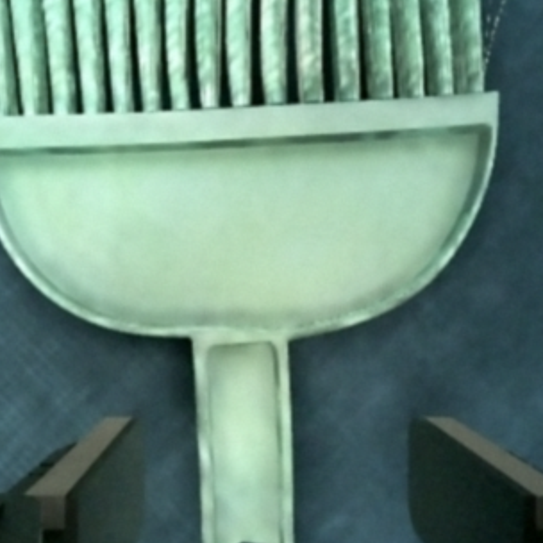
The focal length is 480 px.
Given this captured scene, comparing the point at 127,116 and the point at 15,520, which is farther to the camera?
the point at 127,116

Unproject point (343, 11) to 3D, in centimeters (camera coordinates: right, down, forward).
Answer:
(1.6, -5.9, 11.3)

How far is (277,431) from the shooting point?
11.2 cm

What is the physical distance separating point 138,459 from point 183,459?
33 mm

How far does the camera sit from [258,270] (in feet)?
0.37

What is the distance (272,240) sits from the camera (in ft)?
0.37

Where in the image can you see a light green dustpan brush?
(161,234)

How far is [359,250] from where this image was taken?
115mm

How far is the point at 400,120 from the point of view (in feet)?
0.36

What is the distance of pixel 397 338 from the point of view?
12.0 centimetres

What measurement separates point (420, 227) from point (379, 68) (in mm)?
37

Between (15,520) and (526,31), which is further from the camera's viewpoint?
(526,31)

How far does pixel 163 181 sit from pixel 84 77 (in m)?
0.03

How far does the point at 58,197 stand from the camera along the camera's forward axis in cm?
11.0

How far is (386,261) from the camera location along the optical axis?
11.5 centimetres

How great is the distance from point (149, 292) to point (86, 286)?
0.049 feet

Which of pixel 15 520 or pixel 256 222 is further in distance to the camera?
pixel 256 222

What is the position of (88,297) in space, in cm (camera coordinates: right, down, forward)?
(-4.3, 0.6, 11.0)
